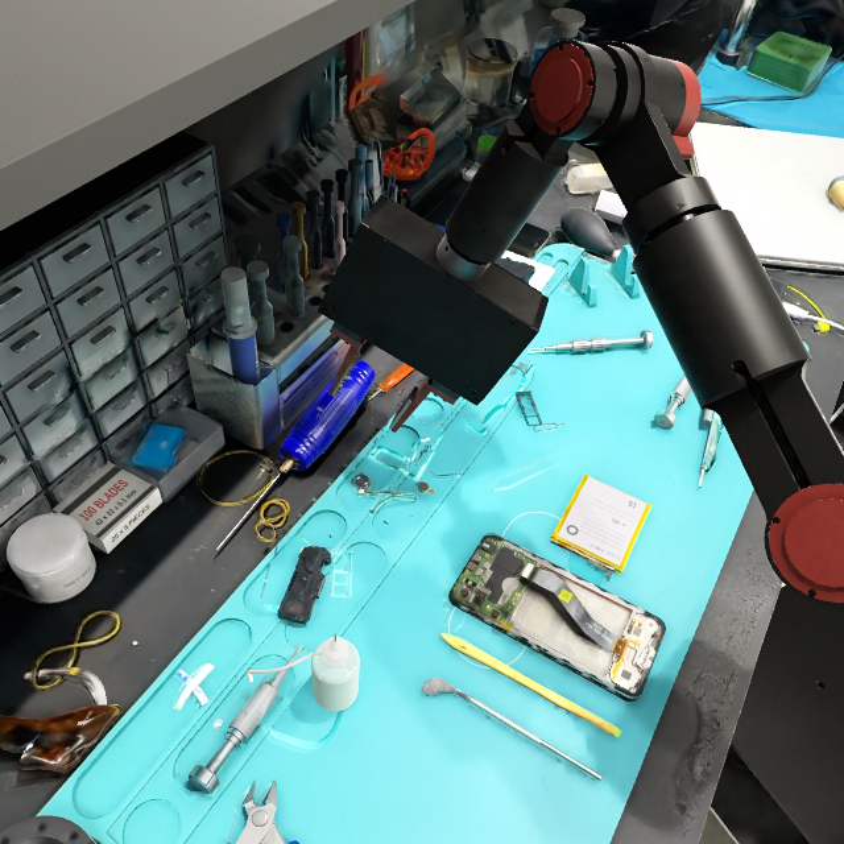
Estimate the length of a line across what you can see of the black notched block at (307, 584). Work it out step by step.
Actual span ≈ 2.5 cm
Edge pixels: (291, 578), (321, 590)
Apparent span = sqrt((321 - 291)^2 + (590 - 578)^2) = 32 px
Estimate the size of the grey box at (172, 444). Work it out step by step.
Actual span ≈ 7.7 cm
Edge pixels: (137, 476), (205, 415)
Apparent span = sqrt((205 - 137)^2 + (476 - 415)^2) = 91 px
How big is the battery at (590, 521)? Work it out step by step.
Actual span ≈ 6.2 cm
Edge pixels: (566, 509), (634, 543)
Apparent span = sqrt((634 - 566)^2 + (543 - 509)^2) = 76 px
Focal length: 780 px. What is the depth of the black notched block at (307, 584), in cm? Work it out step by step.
Distance from the camera = focal length * actual span / apparent span = 780 * 2.5 / 32 = 60.9 cm
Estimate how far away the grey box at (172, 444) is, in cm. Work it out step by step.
Distance from the camera = focal length * actual span / apparent span = 780 * 7.7 / 91 = 66.0 cm
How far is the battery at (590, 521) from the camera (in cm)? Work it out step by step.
Distance from the camera = focal length * actual span / apparent span = 780 * 6.2 / 76 = 63.6 cm
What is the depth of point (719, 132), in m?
1.03
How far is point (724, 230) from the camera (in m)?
0.40
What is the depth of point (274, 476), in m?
0.67
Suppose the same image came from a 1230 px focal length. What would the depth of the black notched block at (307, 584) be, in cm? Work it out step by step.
Distance from the camera = focal length * actual span / apparent span = 1230 * 2.5 / 32 = 96.1 cm
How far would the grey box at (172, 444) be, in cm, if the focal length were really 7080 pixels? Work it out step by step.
Distance from the camera = focal length * actual span / apparent span = 7080 * 7.7 / 91 = 599.1 cm
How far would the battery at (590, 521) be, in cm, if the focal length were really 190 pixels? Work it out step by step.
Distance from the camera = focal length * actual span / apparent span = 190 * 6.2 / 76 = 15.5 cm
